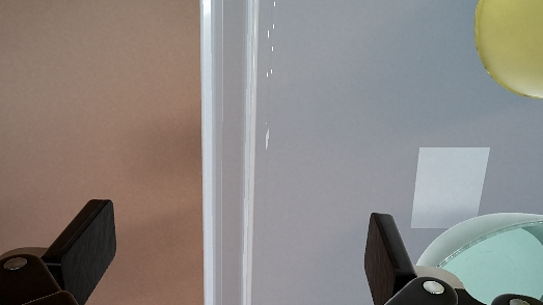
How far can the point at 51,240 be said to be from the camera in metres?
0.26

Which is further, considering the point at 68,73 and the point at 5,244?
the point at 5,244

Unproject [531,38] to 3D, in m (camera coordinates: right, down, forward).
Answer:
(0.101, -0.044, 0.178)

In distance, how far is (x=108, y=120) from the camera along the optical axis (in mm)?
235

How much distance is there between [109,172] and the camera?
244 millimetres

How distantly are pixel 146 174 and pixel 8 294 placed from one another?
145mm

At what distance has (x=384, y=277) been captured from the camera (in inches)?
5.08

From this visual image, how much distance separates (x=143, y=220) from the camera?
0.829ft

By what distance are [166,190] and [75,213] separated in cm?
5.2

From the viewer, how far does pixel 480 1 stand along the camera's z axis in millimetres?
210

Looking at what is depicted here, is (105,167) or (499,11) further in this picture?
(105,167)

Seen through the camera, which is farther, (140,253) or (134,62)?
(140,253)

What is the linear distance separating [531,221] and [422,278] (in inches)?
4.18

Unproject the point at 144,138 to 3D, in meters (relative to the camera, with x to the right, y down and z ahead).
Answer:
(-0.065, -0.007, 0.238)

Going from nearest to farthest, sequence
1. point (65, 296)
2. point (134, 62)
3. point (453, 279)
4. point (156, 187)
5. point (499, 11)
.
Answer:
point (65, 296) < point (453, 279) < point (499, 11) < point (134, 62) < point (156, 187)

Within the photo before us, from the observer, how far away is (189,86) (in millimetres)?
230

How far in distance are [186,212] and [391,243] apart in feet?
0.47

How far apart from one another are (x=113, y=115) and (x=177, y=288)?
0.10 m

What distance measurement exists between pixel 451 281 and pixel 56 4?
204 mm

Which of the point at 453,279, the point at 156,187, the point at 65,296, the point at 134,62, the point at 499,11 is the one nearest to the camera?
the point at 65,296

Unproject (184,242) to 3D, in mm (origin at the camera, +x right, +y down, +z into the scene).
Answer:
(-48, 50, 257)

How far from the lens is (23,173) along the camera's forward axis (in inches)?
9.62

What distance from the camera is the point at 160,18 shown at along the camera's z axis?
8.64 inches
